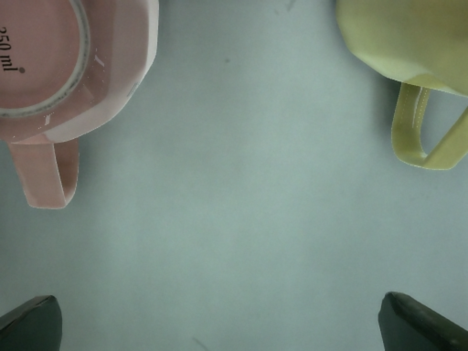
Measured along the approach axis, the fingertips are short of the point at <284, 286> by 9.9 centimetres.
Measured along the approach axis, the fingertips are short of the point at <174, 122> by 13.8 centimetres.
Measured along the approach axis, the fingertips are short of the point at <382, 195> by 12.8 centimetres.
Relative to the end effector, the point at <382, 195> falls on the right.
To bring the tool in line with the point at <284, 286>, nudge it right.
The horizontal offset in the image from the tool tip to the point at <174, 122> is 2.5 centimetres left.
